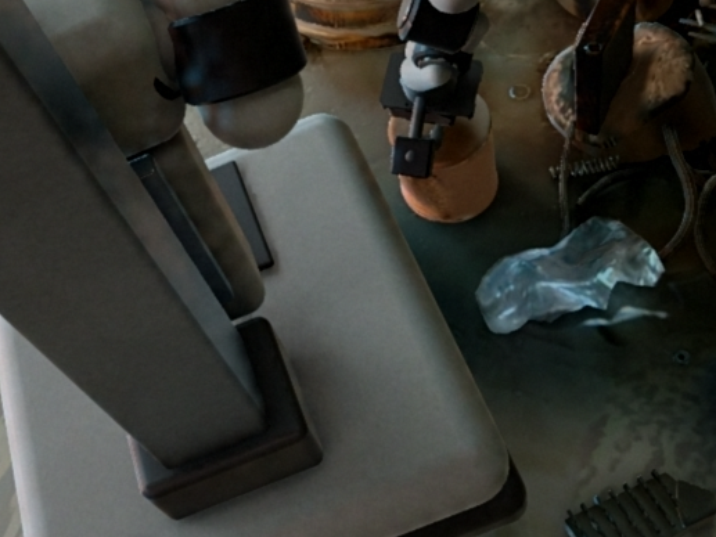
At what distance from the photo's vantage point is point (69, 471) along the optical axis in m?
0.974

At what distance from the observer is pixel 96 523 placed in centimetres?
94.4

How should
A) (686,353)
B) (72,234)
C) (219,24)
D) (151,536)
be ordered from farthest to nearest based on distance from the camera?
(686,353)
(151,536)
(219,24)
(72,234)

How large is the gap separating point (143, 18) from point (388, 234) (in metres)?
0.451

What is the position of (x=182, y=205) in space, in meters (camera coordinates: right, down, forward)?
(-0.142, -0.050, 0.786)

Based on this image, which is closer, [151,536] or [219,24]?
[219,24]

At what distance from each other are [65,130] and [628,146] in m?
0.891

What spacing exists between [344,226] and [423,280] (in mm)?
99

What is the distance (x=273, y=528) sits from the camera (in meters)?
0.919

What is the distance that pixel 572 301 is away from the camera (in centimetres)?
117.2

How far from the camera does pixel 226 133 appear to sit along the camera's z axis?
0.695 m

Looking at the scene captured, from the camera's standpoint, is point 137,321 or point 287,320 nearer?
point 137,321

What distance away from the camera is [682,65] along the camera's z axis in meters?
1.189

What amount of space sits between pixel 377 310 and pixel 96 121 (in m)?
0.465

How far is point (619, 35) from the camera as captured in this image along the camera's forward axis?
45.39 inches

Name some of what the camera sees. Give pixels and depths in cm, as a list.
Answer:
- crumpled plastic sheet (604, 263): 116.7 cm

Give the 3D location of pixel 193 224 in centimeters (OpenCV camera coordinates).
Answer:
(-13.6, -3.6, 80.9)

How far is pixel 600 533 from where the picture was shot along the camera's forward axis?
104.0 centimetres
